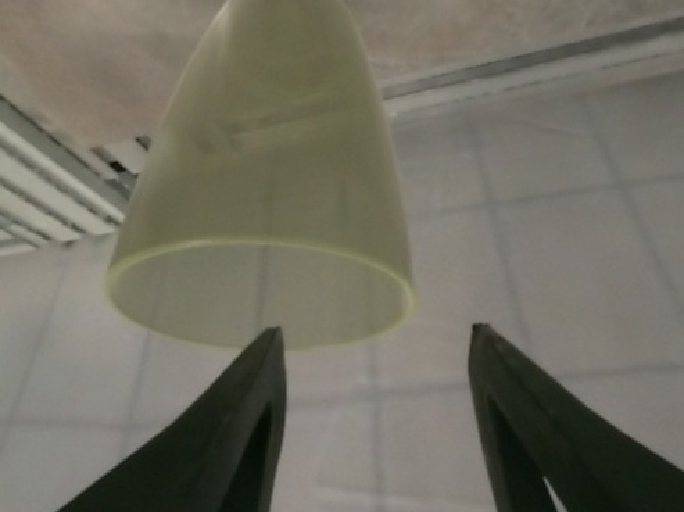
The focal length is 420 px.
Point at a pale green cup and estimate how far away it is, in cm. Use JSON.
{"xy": [305, 143], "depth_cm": 9.1}
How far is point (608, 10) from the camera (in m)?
0.161
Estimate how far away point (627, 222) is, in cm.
20.6
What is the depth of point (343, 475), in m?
0.183
